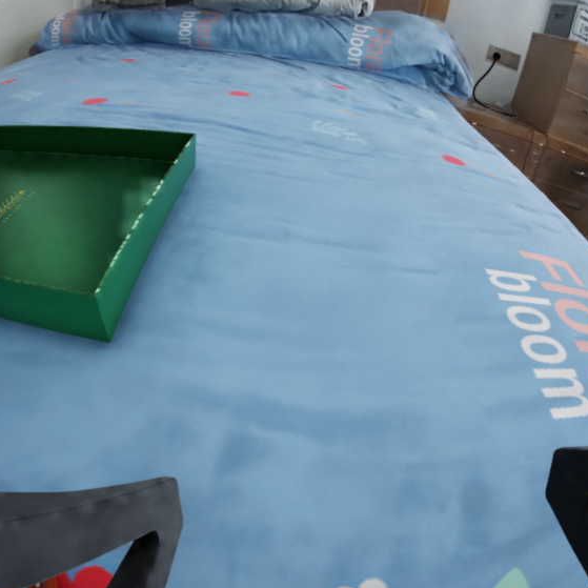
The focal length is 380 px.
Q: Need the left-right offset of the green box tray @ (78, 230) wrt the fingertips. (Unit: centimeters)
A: left: 18.7 centimeters
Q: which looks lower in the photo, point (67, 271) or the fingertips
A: the fingertips
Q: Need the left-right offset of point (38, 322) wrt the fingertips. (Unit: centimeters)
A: left: 16.8 centimeters
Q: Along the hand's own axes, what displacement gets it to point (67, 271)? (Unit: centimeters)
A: left: 17.2 centimeters; up: 5.0 centimeters; forward: 13.3 centimeters
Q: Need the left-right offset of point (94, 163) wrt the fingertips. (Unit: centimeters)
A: left: 23.2 centimeters
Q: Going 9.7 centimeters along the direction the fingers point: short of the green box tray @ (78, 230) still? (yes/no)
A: yes
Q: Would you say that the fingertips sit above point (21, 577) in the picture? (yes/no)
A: yes
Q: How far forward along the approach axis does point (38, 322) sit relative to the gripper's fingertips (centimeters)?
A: 9.8 centimeters
